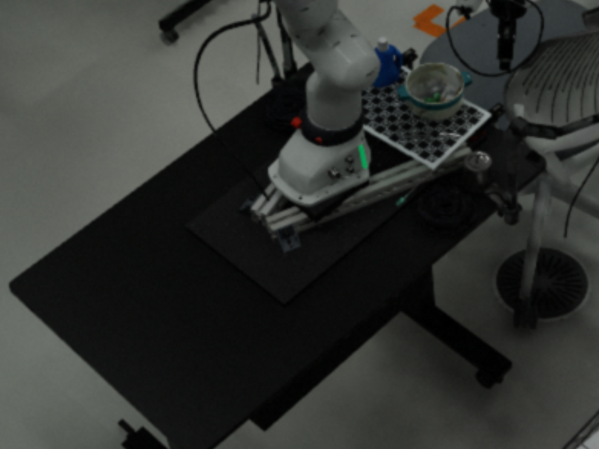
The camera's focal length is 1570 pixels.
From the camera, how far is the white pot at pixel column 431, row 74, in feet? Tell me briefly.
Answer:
Roughly 11.3 ft.
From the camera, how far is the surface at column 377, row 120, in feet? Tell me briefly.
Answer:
Roughly 11.1 ft.
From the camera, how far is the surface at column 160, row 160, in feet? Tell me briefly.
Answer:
Roughly 14.8 ft.
